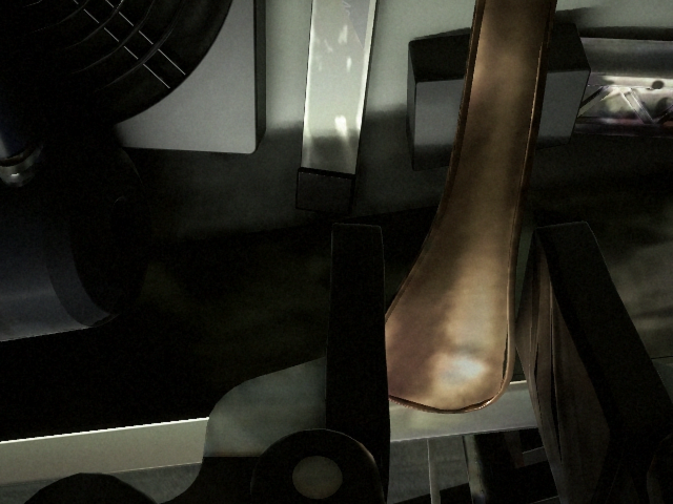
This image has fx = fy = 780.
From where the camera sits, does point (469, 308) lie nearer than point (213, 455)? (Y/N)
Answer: N
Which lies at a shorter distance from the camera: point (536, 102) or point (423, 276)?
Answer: point (536, 102)
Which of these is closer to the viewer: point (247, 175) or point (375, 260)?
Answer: point (375, 260)
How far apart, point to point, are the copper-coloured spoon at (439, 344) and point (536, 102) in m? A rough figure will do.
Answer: 0.04
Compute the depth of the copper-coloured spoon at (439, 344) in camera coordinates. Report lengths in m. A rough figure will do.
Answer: 0.12
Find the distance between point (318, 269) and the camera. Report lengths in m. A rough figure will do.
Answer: 0.23
